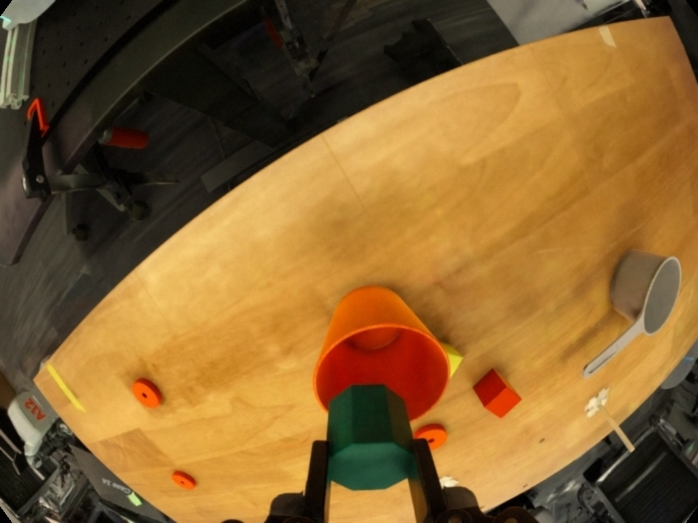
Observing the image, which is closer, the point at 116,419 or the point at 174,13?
the point at 174,13

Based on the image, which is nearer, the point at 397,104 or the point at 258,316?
the point at 397,104

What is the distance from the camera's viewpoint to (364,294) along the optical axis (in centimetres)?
19.8

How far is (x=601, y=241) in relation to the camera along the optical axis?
219 millimetres

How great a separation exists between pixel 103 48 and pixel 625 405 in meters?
0.788

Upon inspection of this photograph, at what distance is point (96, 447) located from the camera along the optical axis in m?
0.295

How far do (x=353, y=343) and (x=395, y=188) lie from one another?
12.6 centimetres

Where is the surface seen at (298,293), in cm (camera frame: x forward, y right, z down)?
(22.4, -3.9, 2.5)

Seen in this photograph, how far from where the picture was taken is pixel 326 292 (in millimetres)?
225

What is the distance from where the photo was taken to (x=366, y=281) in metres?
0.223

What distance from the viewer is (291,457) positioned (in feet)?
0.909

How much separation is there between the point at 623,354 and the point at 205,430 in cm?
53.8

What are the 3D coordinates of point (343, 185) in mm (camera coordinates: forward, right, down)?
(204, -4, -54)

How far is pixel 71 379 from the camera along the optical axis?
0.835 ft

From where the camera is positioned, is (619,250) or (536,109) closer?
(536,109)

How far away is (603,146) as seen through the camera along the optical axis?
0.194 m

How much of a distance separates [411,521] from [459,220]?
46.6 centimetres
